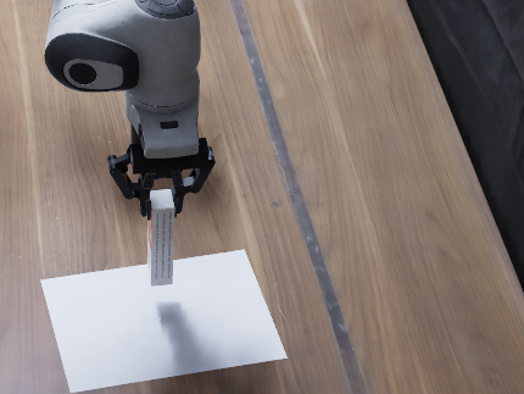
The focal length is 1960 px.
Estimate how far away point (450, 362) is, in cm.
248.2
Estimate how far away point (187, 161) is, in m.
2.304
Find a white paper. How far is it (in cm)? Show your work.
Pixel: (198, 332)
Opposite edges: (54, 336), (265, 302)
Span in the image = √((265 - 54)² + (336 - 302)²) = 214 px
True span ≈ 28.0 cm
Distance from the camera = focal length · true span / span in the image = 1960 · 28.0 / 214 = 256.4 cm
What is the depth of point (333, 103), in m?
2.925
